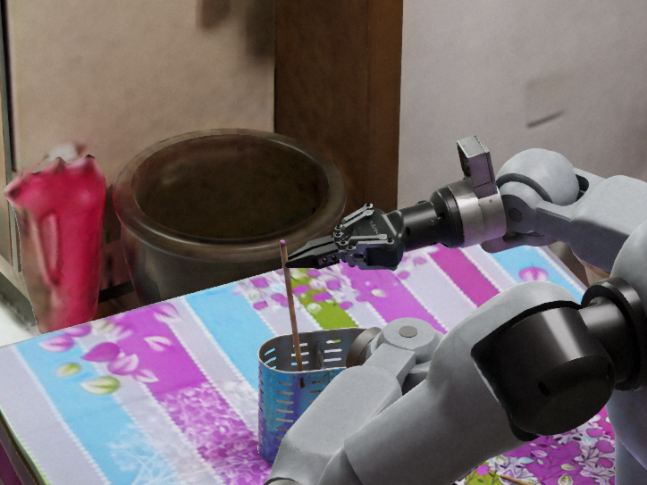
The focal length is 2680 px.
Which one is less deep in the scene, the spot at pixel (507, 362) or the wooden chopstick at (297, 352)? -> the spot at pixel (507, 362)
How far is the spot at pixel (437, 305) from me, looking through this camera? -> 340 centimeters
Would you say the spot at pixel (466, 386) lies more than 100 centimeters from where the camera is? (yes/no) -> yes
